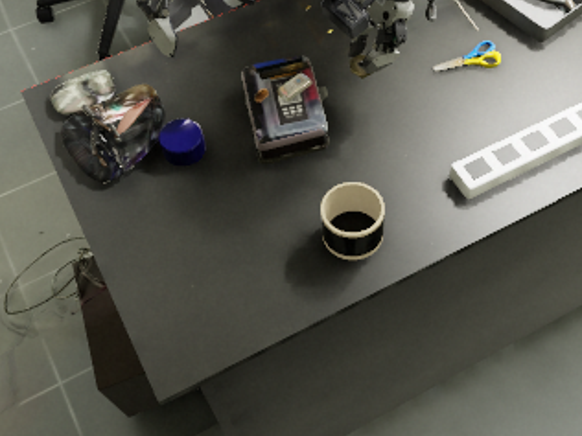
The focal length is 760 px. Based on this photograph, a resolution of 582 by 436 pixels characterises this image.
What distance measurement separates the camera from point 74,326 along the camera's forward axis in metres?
1.974

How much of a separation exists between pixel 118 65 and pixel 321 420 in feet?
2.509

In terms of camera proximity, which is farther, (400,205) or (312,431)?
(312,431)

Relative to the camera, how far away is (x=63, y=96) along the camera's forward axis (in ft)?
4.252

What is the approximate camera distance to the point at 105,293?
176.7 cm

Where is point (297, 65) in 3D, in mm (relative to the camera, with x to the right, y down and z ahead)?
(12, -245, 1244)

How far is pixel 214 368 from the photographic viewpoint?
3.406 feet

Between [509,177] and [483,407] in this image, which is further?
[483,407]

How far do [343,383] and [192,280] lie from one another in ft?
1.386

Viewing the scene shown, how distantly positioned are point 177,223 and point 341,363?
0.377 metres

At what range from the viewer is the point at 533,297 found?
1.544 m

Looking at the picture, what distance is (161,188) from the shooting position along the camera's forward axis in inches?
47.43

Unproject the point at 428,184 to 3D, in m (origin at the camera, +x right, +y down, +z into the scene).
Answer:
(0.213, -0.051, 1.170)

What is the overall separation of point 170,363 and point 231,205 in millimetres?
263

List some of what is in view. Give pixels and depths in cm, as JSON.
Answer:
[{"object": "dark blue cylinder", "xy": [177, 140], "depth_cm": 120.5}, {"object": "socket strip", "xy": [503, 155], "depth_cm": 115.1}, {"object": "parts case", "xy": [301, 116], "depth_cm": 119.5}, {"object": "grey tray", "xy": [542, 19], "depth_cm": 133.4}]

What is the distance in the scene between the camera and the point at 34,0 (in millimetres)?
2620

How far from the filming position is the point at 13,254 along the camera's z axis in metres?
2.101

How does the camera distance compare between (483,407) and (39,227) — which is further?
(39,227)
